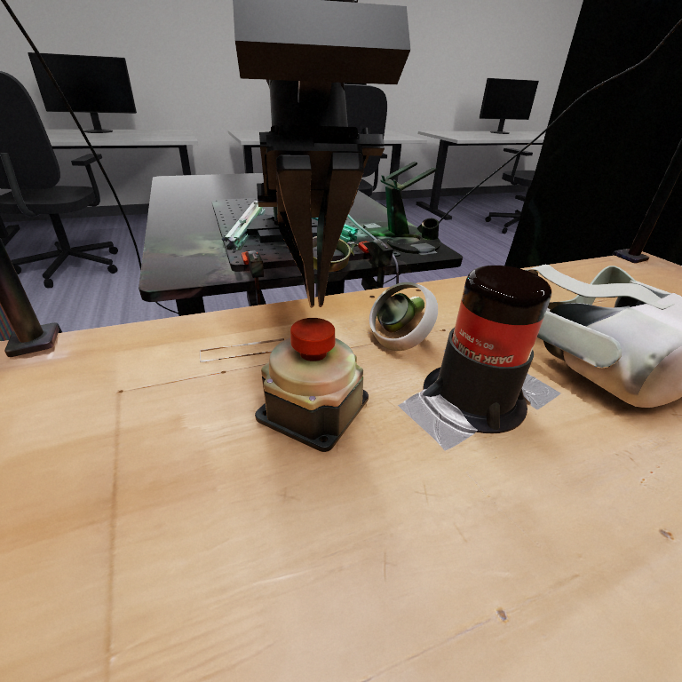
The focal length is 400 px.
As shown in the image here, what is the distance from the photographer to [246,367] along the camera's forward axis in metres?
0.45

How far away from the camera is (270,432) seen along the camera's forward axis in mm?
368

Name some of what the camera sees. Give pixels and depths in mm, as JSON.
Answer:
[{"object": "white ring", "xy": [389, 314], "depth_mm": 512}, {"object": "stop button", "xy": [313, 408], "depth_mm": 332}, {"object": "white vr headset", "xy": [623, 360], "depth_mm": 387}, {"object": "black holder", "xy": [462, 383], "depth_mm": 376}, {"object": "dark cylindrical container", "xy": [506, 313], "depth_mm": 326}]

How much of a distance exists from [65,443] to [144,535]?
5.12 inches

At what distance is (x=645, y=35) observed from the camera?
78.3 cm

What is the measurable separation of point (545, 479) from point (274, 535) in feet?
0.74

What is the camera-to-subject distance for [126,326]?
510 millimetres

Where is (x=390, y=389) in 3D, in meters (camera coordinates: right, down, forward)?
(0.053, 0.052, 0.426)

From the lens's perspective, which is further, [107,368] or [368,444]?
[107,368]

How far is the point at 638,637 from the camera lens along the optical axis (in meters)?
0.24

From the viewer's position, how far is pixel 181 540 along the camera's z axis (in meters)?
0.28

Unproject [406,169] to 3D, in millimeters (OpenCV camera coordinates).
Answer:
(139, -365, 845)

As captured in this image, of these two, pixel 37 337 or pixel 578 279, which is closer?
pixel 37 337

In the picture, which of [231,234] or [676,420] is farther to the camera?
[231,234]

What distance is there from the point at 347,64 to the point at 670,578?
386 mm

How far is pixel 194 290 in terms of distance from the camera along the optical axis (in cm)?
64.8

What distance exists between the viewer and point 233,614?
243 millimetres

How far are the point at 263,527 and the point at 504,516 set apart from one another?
183 millimetres
